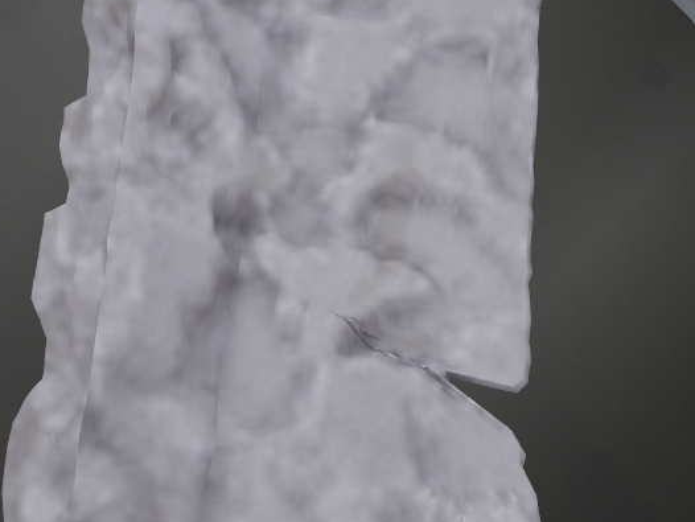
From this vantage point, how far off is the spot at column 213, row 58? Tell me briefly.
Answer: It's roughly 57.4 cm from the lens.
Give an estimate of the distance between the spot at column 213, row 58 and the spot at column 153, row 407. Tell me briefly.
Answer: I'd say 7.5 cm.
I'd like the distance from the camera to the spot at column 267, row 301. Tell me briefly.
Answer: 56.6 cm.
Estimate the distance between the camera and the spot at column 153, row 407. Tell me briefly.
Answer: I'd estimate 54.4 cm.
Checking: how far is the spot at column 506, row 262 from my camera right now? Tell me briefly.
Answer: 57.0 cm or so.
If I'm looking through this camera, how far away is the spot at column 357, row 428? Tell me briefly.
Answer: Somewhere near 55.0 cm.
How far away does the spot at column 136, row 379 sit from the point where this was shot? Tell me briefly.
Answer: Estimated at 54.3 cm.
